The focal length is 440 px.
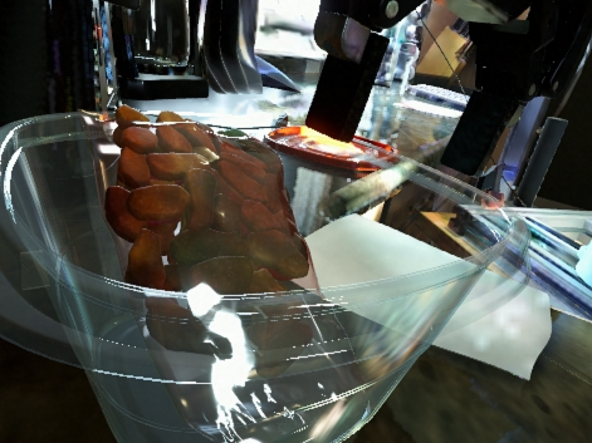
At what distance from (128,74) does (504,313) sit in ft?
2.012

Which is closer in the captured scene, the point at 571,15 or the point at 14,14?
the point at 571,15

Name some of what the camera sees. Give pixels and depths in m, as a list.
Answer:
- clear plastic bowl [234, 421]: 0.103 m

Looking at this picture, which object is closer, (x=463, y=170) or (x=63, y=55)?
(x=463, y=170)

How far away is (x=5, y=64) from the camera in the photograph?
0.867ft

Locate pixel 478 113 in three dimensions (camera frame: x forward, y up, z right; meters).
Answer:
(0.221, 0.051, 0.087)

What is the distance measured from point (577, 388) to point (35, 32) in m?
0.351

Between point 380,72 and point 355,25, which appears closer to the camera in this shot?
point 355,25

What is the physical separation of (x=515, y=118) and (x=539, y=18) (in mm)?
50

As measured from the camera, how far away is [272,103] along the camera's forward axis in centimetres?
85.7

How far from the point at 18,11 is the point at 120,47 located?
433 millimetres

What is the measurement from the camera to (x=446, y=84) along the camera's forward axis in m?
1.697

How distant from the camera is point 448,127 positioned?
0.921m

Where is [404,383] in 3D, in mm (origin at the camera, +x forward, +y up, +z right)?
(194, -72, 47)

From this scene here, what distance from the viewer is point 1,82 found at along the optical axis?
26.6 centimetres

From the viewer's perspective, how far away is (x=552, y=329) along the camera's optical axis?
0.848 ft

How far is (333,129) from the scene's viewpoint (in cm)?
16.3

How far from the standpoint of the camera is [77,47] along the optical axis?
11.06 inches
